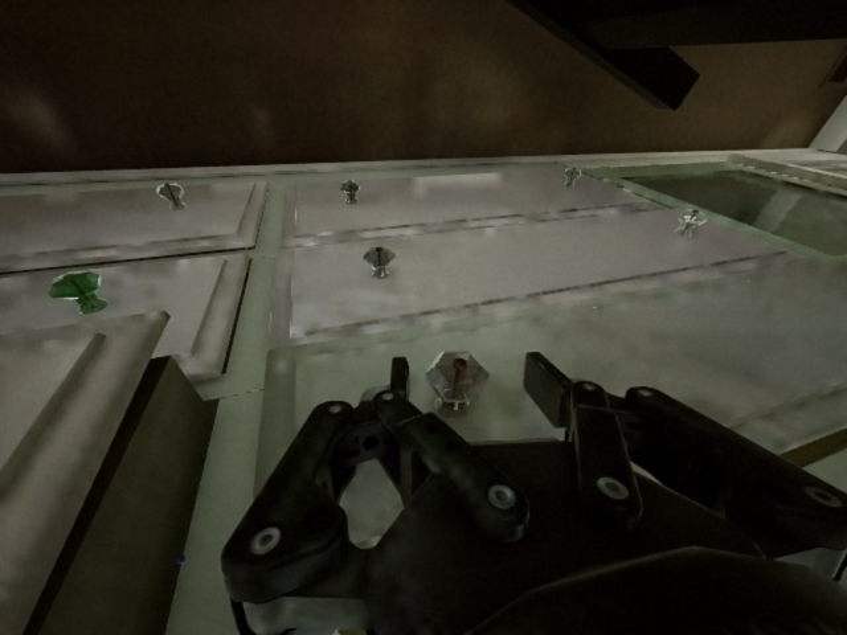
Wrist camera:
Prompt: To get my fingers lined up with point (561, 359), which way and how far do I move sideways? No need to be exact.
Response: right: 0.08 m

Prompt: To get my fingers lined up with point (657, 344), which way and how far do I move sideways? No need to be exact.
Response: right: 0.15 m

Prompt: To get my fingers lined up with point (740, 269), which way and how far do I move sideways? No need to be exact.
Response: right: 0.37 m

Prompt: How much reach is still needed along the approach axis to get level with point (740, 269)? No need to be exact.
Response: 0.19 m

Prompt: Give the along-axis distance from the fingertip plane to point (657, 344). No need to be exact.
Response: 0.05 m

Prompt: Which one, up or down in the camera frame, makes the tool point straight at point (740, 269)?
Response: up

Prompt: How deep is point (561, 359) relative to the fingertips, in the gripper's pointing direction? No need to be exact.
Response: 0.03 m

